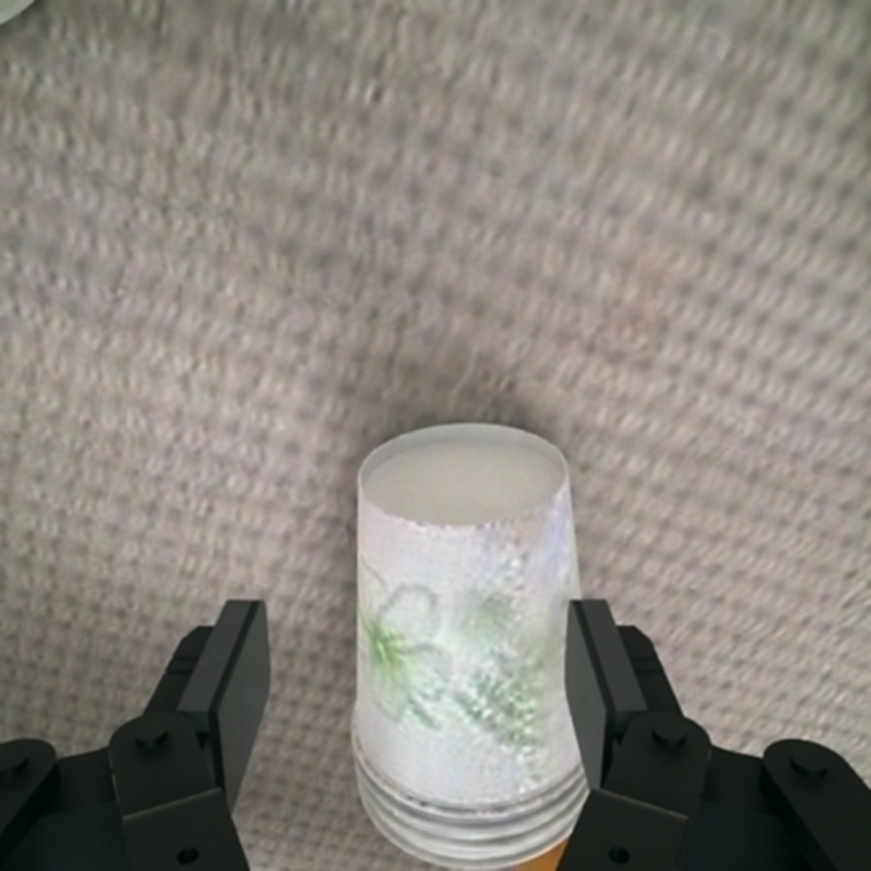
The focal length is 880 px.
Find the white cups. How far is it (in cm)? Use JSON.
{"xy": [448, 629], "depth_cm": 20.5}
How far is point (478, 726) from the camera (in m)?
0.21
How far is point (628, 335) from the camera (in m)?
0.23
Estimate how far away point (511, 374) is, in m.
0.23
